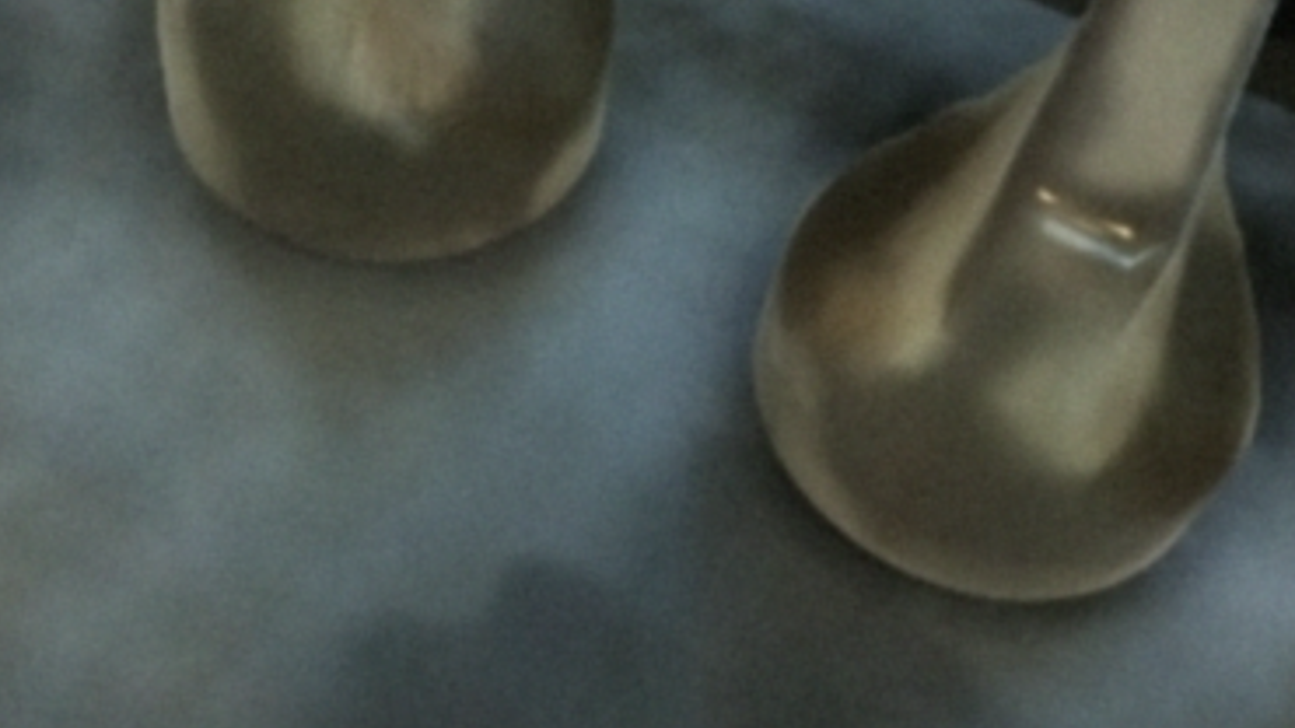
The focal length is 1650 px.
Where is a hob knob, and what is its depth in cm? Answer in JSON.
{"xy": [992, 323], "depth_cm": 11.8}
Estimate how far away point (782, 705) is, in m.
0.14
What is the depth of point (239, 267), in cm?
15.6
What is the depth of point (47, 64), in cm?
16.8
